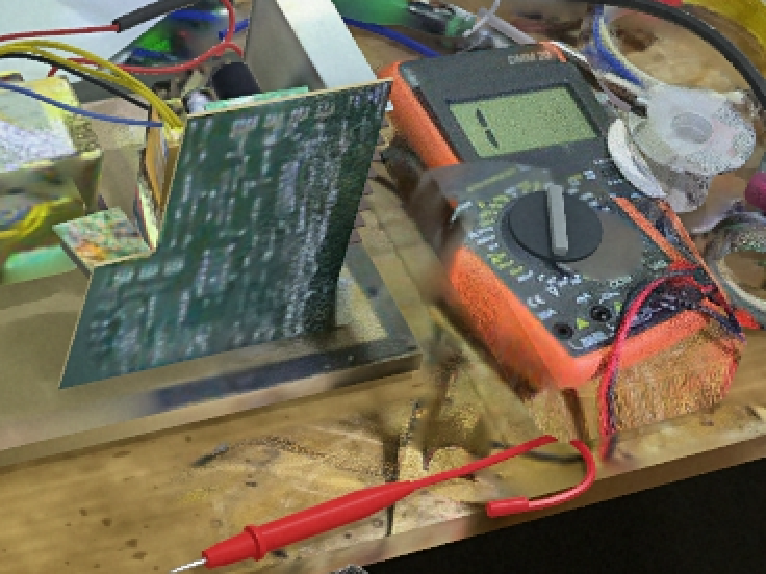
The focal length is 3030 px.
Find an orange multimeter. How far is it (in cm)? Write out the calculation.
Position in the image: (558, 202)
Edges: (456, 289), (653, 174)
Size in pixels = √((653 - 456)² + (289 - 174)²) = 228 px
Physical size ≈ 9.8 cm
Distance from the camera = focal length × physical size / size in pixels = 3030 × 9.8 / 228 = 130.2 cm
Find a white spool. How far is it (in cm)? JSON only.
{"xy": [687, 136], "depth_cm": 128.4}
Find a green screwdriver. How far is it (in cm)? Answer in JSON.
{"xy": [402, 7], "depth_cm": 133.9}
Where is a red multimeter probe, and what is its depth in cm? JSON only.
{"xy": [304, 523], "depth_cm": 115.6}
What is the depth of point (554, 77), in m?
1.297
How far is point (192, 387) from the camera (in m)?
1.190
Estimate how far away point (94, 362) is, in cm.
117.7
